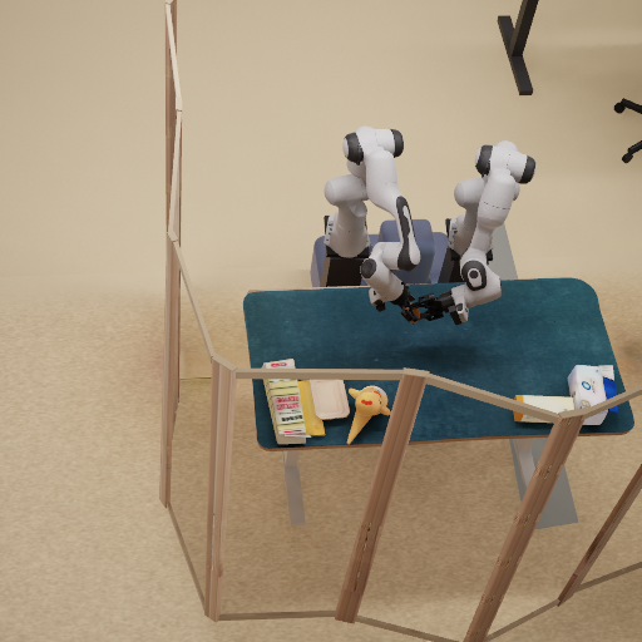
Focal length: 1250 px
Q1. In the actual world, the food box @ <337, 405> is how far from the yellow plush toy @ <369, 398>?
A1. 0.16 m

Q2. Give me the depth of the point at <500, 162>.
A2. 4.41 m

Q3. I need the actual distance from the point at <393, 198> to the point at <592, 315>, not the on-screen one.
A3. 1.09 m

